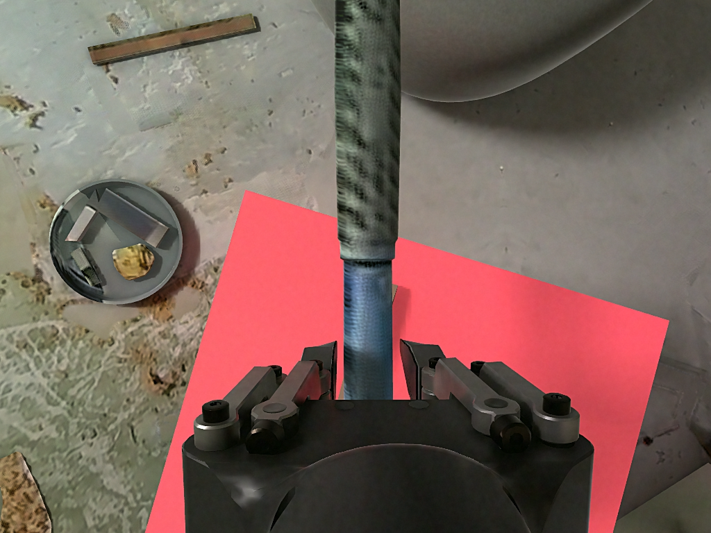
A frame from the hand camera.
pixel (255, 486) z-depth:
10.4 cm.
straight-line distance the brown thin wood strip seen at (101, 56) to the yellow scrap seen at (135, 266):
30.0 cm.
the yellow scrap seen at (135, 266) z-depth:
74.5 cm.
